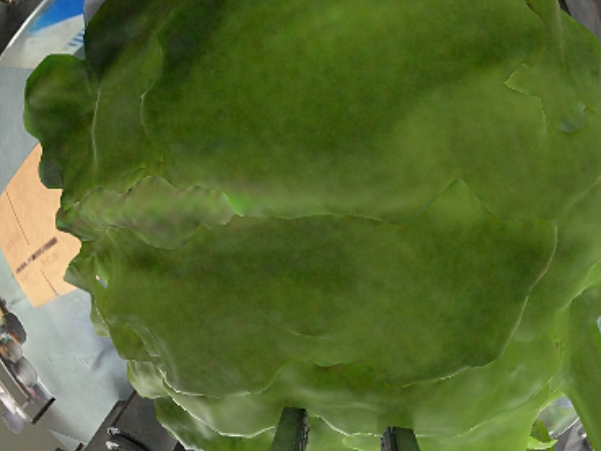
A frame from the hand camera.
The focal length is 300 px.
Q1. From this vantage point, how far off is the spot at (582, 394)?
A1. 0.058 meters

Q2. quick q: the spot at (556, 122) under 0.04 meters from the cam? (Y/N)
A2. N

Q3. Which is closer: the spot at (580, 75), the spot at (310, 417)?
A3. the spot at (580, 75)

